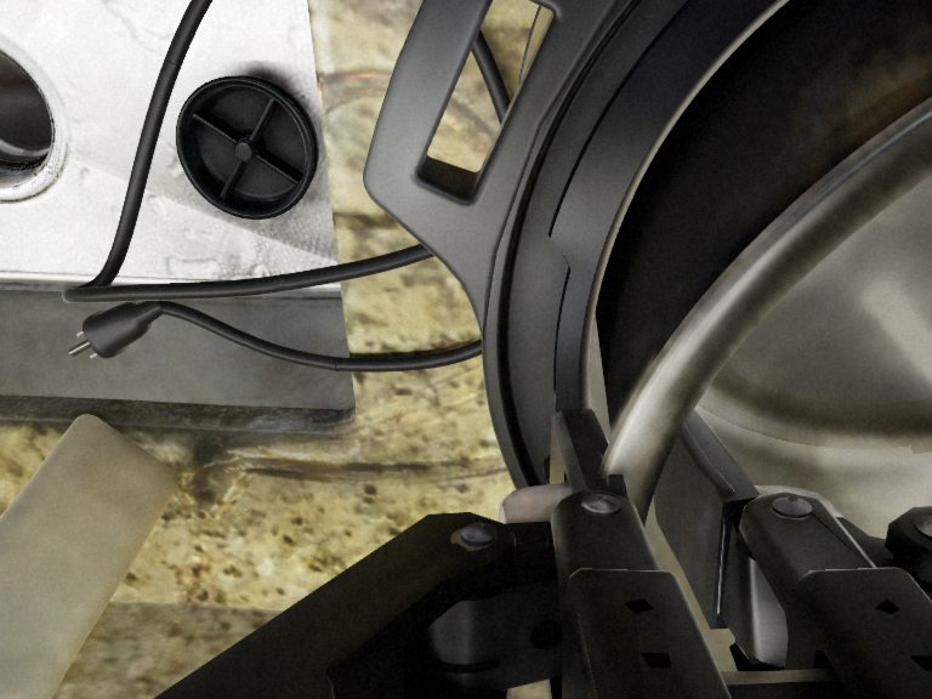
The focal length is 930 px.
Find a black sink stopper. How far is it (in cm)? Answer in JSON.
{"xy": [263, 137], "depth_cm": 53.9}
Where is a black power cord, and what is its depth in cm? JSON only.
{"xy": [104, 337], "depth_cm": 45.0}
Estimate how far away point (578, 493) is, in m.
0.129
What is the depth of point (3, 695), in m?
0.365
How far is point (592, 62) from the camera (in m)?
0.170
